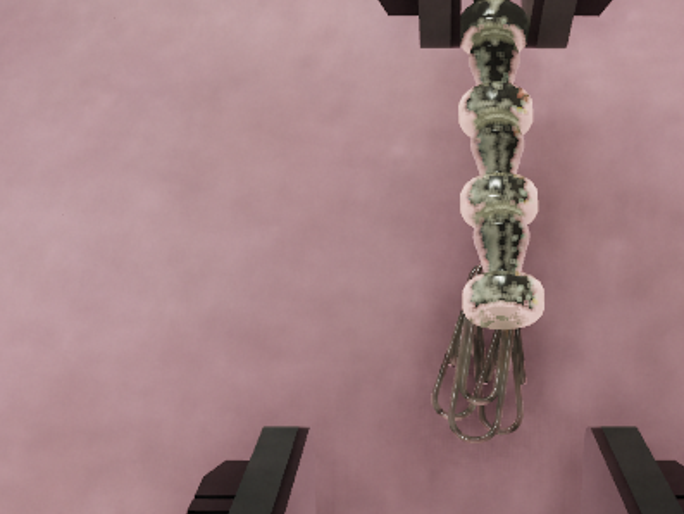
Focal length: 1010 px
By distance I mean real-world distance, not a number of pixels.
Input: What's the distance between the spot at (x=453, y=347) and the spot at (x=466, y=359)? Answer in a sentence.
Output: The distance separating the spot at (x=453, y=347) and the spot at (x=466, y=359) is roughly 0.4 cm.
Input: Depth check: which is nearer the camera, the spot at (x=453, y=347) or the spot at (x=274, y=464)? Answer in a sentence.
Output: Weighing the spot at (x=453, y=347) against the spot at (x=274, y=464) for camera distance, the nearer is the spot at (x=274, y=464).
Input: distance from camera to the spot at (x=445, y=16)? Answer in a sentence.
Output: By my estimate, the spot at (x=445, y=16) is 15.8 cm from the camera.
Input: What depth does the camera see the spot at (x=243, y=507) at? Answer in a sentence.
Output: By my estimate, the spot at (x=243, y=507) is 12.0 cm from the camera.
Input: How far is the spot at (x=466, y=359) from where the picture was taken? Answer in a sentence.
Output: The range from the camera to the spot at (x=466, y=359) is 14.8 cm.
